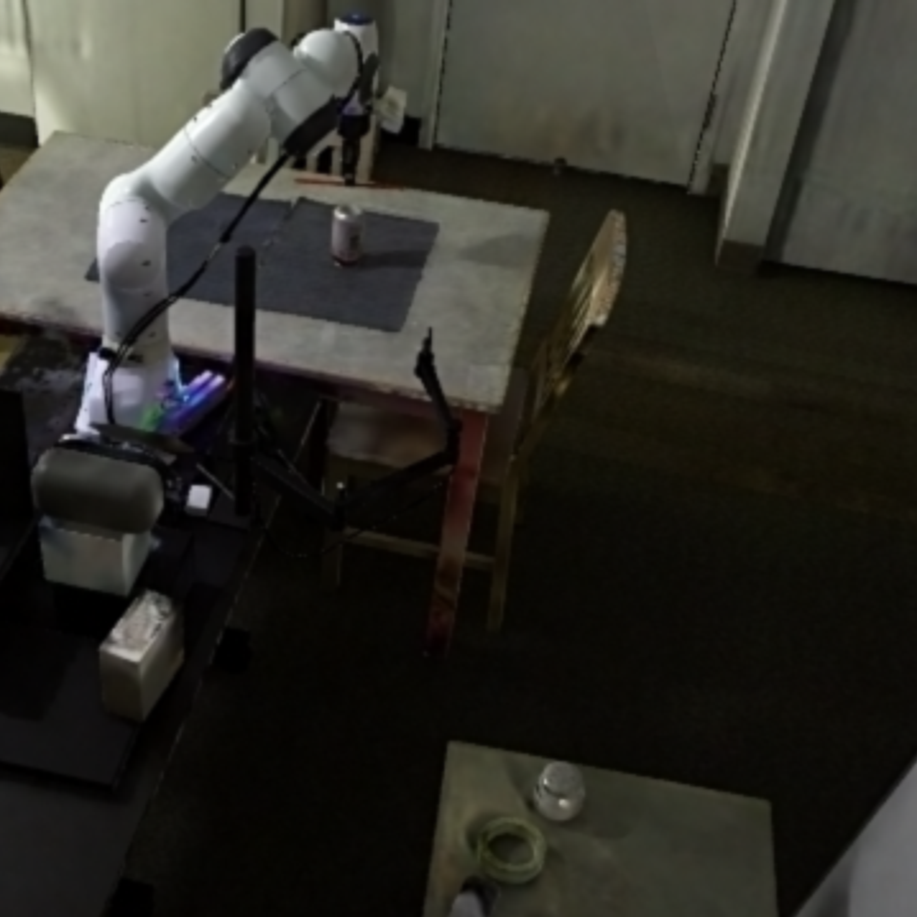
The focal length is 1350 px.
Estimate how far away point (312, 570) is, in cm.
323.8
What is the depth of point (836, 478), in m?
3.565
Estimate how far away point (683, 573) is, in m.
3.277
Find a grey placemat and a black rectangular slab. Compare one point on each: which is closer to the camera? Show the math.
Grey placemat: pixel (318, 292), depth ≈ 277.6 cm
Black rectangular slab: pixel (3, 721), depth ≈ 192.0 cm
Depths: 192.0 < 277.6
Closer: black rectangular slab
